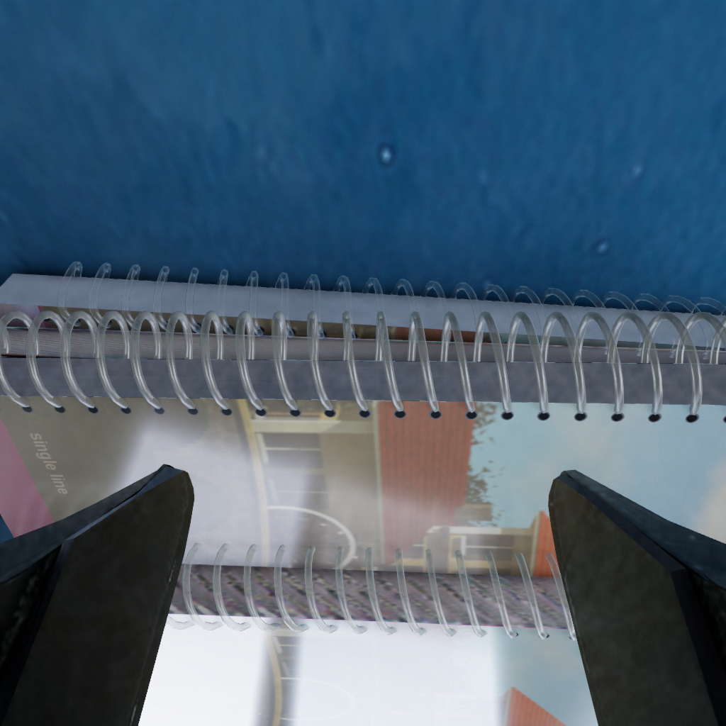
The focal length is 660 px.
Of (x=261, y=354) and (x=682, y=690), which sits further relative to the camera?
(x=261, y=354)

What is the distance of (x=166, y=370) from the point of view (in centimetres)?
20.6

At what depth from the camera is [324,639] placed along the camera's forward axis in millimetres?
238

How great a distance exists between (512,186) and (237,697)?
0.23 metres

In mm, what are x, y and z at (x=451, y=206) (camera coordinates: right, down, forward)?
(29, -50, 213)

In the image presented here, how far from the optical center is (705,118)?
19.2 centimetres

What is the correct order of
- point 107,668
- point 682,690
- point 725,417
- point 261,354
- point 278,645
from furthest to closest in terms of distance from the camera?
point 278,645
point 261,354
point 725,417
point 107,668
point 682,690

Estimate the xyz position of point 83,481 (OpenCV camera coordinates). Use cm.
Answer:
(-9.4, 4.0, 22.2)

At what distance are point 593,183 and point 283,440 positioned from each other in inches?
4.93

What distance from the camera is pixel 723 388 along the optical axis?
0.19 metres

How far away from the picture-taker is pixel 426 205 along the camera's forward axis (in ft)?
0.70

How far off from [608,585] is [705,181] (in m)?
0.14

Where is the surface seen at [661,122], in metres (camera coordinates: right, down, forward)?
(0.087, -0.070, 0.193)

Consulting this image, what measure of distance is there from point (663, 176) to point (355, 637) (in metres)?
0.18

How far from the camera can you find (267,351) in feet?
0.71

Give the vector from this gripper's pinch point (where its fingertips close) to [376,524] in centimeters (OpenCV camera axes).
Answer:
(0.4, 3.3, 8.2)

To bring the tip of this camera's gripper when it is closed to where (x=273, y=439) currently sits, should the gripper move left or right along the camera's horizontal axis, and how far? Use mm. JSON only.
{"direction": "left", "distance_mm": 28}

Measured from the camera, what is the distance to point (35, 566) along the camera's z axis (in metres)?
0.09

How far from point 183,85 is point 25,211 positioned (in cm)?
7.5

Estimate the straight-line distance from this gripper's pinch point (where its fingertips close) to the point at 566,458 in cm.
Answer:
8.4

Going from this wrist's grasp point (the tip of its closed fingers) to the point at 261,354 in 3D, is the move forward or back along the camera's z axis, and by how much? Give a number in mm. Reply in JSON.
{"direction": "forward", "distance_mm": 72}

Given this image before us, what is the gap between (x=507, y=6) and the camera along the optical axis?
17.7cm

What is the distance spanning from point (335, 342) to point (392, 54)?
89mm

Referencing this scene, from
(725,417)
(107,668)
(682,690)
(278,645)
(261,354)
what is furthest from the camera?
(278,645)

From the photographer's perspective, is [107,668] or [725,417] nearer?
[107,668]

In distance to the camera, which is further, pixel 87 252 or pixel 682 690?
pixel 87 252

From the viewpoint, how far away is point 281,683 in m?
0.27
